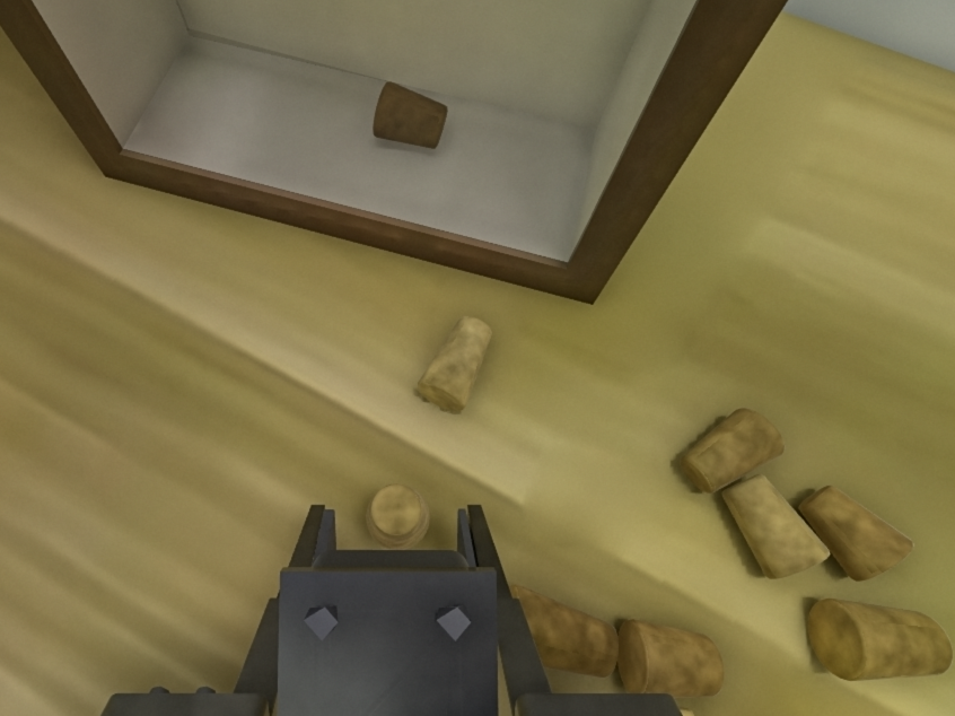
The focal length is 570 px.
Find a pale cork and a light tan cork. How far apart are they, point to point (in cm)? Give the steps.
Pale cork: pixel (771, 542), depth ≈ 18.8 cm
Light tan cork: pixel (401, 505), depth ≈ 17.2 cm
Offset across the image ≈ 12.3 cm
Depth offset = 18.8 − 17.2 = 1.6 cm
Total distance = √(offset across the image² + depth offset²) = √(12.3² + 1.6²) = 12.4 cm
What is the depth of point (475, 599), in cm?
7.1
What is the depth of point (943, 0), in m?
0.257
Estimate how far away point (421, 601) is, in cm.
7.1
